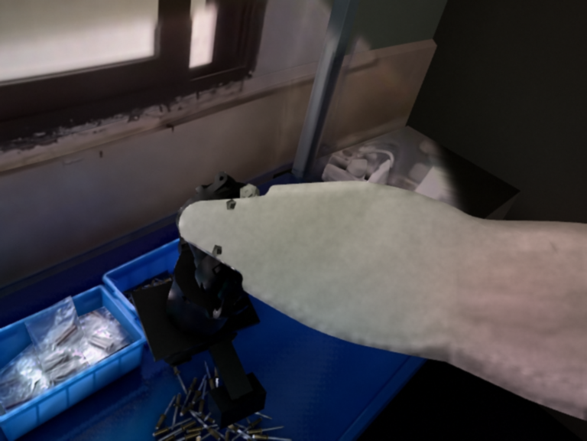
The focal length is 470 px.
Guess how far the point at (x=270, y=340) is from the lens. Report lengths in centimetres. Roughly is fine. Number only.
58

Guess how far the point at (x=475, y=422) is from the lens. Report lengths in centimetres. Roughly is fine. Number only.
142

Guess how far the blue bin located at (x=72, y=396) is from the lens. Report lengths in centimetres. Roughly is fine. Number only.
46

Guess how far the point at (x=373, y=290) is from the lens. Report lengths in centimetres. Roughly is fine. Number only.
25

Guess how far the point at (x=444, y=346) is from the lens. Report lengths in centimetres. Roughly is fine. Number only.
24

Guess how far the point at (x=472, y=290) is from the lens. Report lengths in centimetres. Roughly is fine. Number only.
24

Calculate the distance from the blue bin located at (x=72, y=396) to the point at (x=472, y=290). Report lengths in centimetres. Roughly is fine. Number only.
40

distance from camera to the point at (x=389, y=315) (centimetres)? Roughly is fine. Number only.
25

